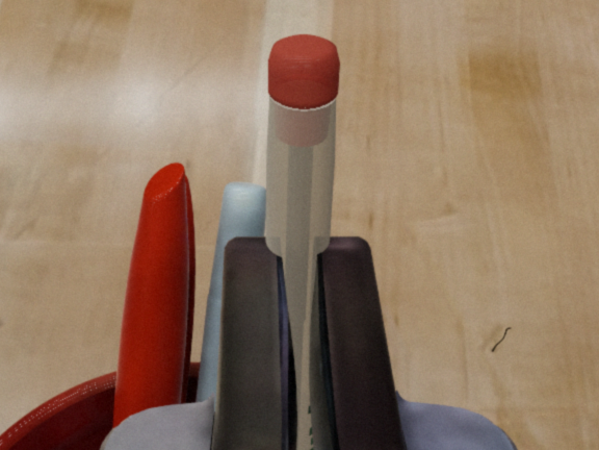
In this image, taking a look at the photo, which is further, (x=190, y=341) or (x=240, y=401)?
(x=190, y=341)

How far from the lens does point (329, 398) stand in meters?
0.090

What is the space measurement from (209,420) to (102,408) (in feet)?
0.284

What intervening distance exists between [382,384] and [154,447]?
0.024 metres

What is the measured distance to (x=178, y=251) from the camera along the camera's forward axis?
15.3 cm

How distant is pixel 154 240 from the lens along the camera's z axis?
0.495 feet

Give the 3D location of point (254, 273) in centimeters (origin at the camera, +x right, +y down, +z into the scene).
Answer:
(-0.5, 0.6, 10.6)

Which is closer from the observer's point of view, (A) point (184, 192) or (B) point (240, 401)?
(B) point (240, 401)

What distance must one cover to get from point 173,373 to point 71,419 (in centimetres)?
2.6

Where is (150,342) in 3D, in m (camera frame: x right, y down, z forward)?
(-0.026, 0.020, 0.155)

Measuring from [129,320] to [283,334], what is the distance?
64 millimetres

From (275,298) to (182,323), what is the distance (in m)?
0.059

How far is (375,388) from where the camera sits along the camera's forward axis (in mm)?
92

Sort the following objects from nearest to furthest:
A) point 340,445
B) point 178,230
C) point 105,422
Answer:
point 340,445
point 178,230
point 105,422

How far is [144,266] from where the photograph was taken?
0.499ft

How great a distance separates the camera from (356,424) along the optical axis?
0.288ft

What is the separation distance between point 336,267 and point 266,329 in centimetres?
1.3

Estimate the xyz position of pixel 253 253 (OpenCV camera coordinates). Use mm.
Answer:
(-6, 4, 109)

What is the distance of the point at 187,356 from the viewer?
0.167m

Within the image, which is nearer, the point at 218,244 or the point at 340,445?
the point at 340,445

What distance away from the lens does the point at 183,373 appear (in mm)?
167

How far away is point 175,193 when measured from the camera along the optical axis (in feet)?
0.493

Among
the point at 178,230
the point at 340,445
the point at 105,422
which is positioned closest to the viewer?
the point at 340,445
